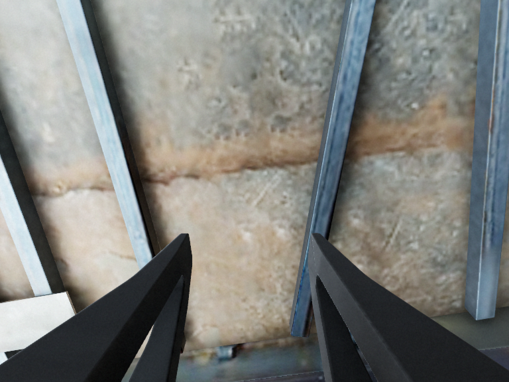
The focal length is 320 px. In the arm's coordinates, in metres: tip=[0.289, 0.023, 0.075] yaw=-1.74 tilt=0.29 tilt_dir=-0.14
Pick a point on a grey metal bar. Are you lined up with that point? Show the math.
Grey metal bar: at (484, 264)
Where the gripper would land: (251, 194)
Gap right in the picture: about 0.126 m
Gap up in the picture: about -0.034 m
Picture right, in the arm's axes = (cos(yaw), sin(yaw)) = (cos(-1.74), sin(-1.74)) = (-0.168, -0.986)
Picture up, in the arm's axes = (-sin(yaw), cos(yaw)) = (0.986, -0.168)
Move = gap right * picture right + gap up * picture up = 0.126 * (-0.168, -0.986) + (-0.034) * (0.986, -0.168) = (-0.055, -0.119) m
Target = tip + move = (0.289, 0.023) + (-0.055, -0.119) = (0.234, -0.096) m
Distance to move = sqrt((-0.055)^2 + (-0.119)^2) = 0.131 m
Lined up (within 0.02 m)? 0.131 >= 0.02, so no
